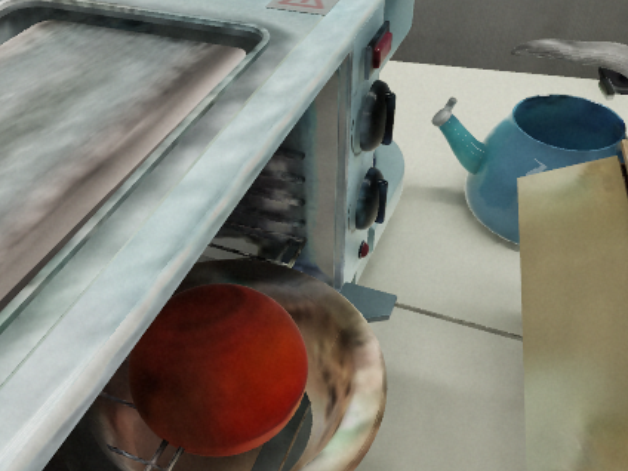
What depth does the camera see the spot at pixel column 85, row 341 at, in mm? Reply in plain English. Roughly 154 mm from the viewpoint.
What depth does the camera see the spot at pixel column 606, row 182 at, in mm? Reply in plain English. Roughly 352 mm from the viewpoint.
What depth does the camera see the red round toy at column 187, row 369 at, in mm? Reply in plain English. Roughly 260 mm from the viewpoint.
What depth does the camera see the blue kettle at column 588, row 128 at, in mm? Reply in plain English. Roughly 524 mm from the viewpoint.
